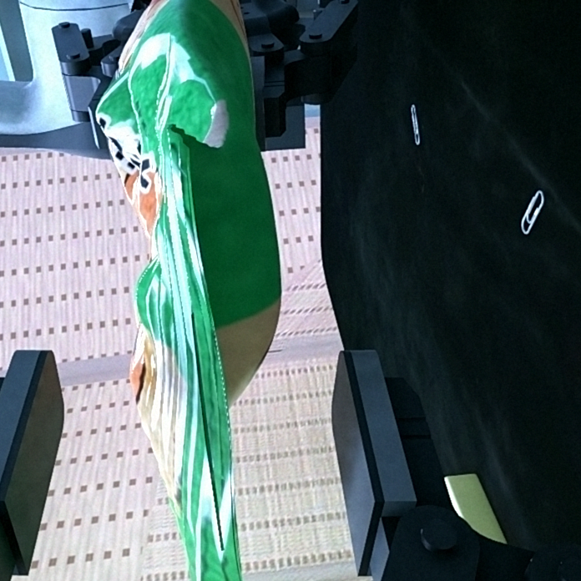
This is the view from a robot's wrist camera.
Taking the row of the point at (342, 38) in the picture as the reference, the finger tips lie below it.
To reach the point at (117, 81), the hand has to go left.
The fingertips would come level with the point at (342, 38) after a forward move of 185mm.
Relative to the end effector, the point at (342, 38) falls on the right.
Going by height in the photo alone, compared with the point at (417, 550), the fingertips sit higher.
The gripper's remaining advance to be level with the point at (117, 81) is 92mm.
